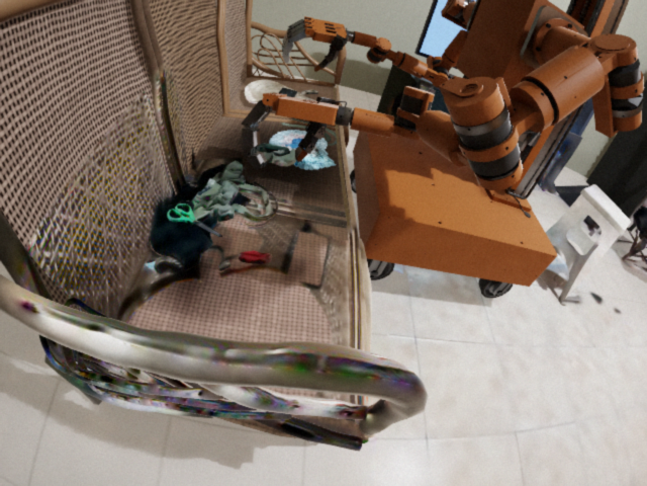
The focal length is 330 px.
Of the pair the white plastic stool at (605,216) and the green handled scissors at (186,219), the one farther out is the white plastic stool.
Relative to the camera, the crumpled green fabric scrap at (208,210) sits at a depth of 66 cm.
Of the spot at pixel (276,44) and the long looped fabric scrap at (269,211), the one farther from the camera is the spot at pixel (276,44).
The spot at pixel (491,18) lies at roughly 66 cm from the camera.
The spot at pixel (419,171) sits 95 cm from the camera.
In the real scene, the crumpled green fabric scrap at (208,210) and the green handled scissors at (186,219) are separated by 6 cm, point to point.
